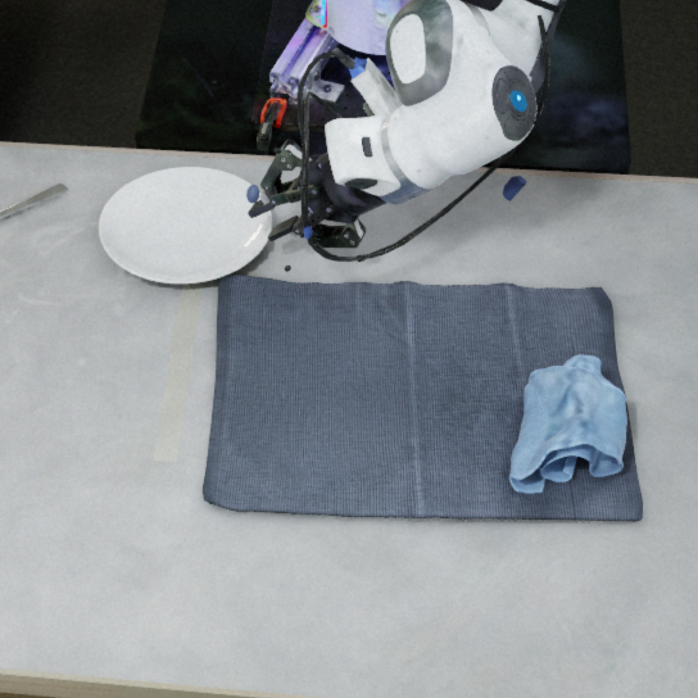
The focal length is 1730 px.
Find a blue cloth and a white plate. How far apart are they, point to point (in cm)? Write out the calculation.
Blue cloth: at (572, 404), depth ~ 169.6 cm
White plate: at (198, 226), depth ~ 197.9 cm
Difference across the image ~ 42.0 cm
Depth difference = 197.9 - 169.6 = 28.3 cm
Total distance = sqrt(difference across the image**2 + depth difference**2) = sqrt(42.0**2 + 28.3**2) = 50.6 cm
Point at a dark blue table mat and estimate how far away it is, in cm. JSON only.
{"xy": [367, 433], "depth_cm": 176.1}
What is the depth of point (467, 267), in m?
1.928
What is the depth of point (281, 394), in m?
1.802
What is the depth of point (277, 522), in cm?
168.9
